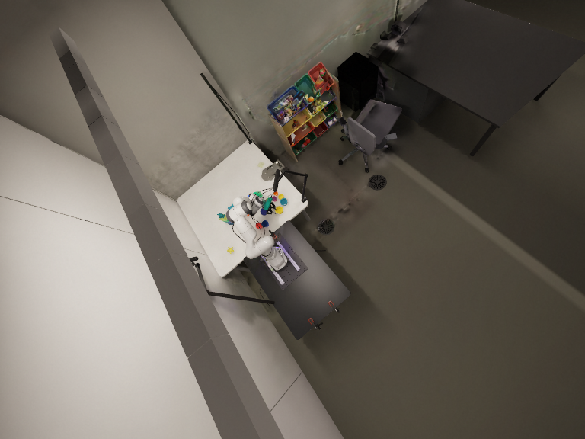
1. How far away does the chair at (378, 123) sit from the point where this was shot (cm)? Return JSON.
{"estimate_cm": 276}
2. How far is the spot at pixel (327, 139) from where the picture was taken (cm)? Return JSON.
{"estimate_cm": 334}
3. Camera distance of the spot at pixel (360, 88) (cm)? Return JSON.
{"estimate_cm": 299}
